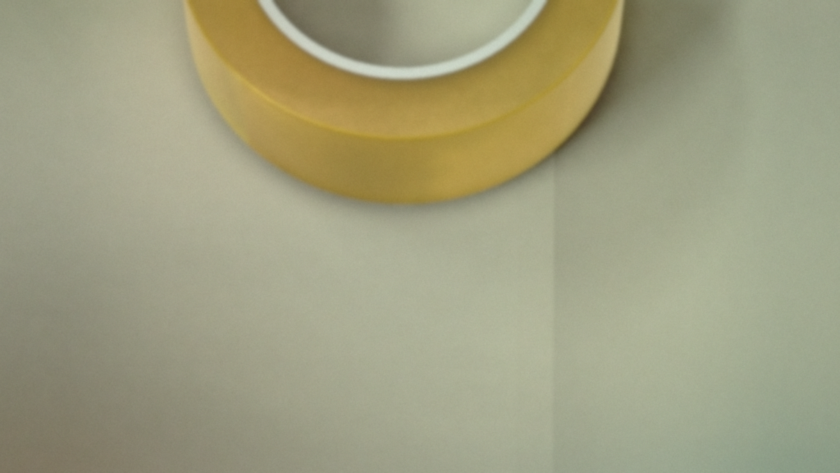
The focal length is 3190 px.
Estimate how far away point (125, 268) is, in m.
0.80
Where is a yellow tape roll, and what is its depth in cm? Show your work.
Position in the image: (328, 117)
Edge pixels: (213, 102), (593, 102)
Size in pixels = 593 - 213 = 380 px
True size ≈ 9.5 cm
Depth = focal length × true size / size in pixels = 3190 × 9.5 / 380 = 79.8 cm
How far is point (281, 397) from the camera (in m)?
0.79
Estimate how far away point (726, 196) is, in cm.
80.6
